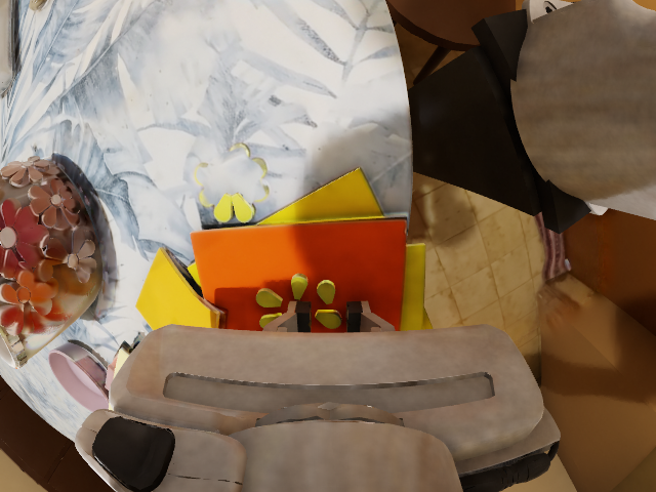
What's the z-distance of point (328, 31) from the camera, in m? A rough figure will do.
0.15

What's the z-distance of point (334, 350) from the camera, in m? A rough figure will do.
0.13

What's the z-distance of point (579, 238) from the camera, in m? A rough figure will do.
0.79

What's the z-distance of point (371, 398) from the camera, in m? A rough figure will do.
0.10

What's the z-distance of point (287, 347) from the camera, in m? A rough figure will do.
0.13

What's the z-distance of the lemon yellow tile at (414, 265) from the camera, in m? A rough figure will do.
0.19

